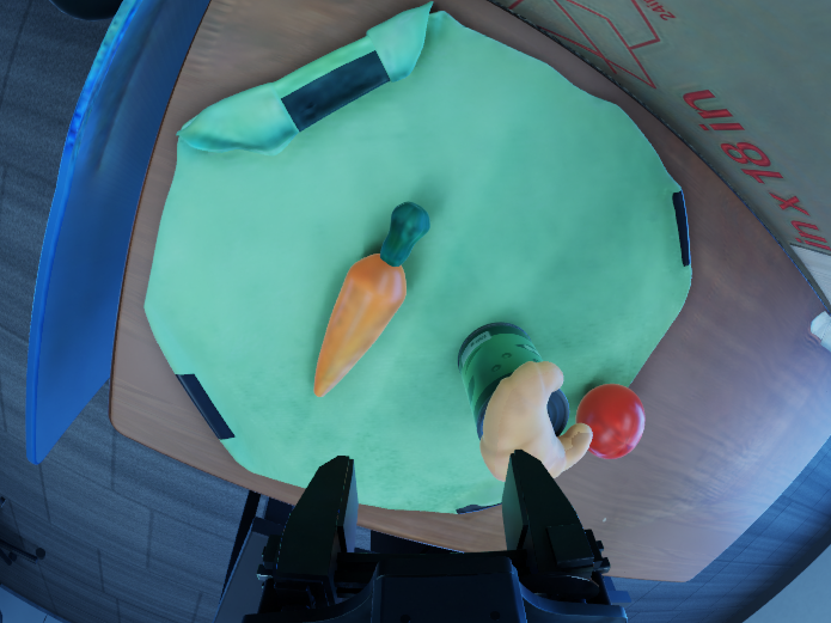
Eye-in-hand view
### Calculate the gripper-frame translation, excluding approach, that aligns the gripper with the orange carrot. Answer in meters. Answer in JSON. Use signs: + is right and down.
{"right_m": -0.03, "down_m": -0.04}

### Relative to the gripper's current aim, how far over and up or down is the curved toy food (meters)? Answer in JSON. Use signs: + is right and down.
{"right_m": 0.04, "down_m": 0.00}

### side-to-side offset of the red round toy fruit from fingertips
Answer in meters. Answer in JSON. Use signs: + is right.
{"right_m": 0.11}

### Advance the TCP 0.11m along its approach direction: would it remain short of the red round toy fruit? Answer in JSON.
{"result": false}

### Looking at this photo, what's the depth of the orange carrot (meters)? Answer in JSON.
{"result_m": 0.19}

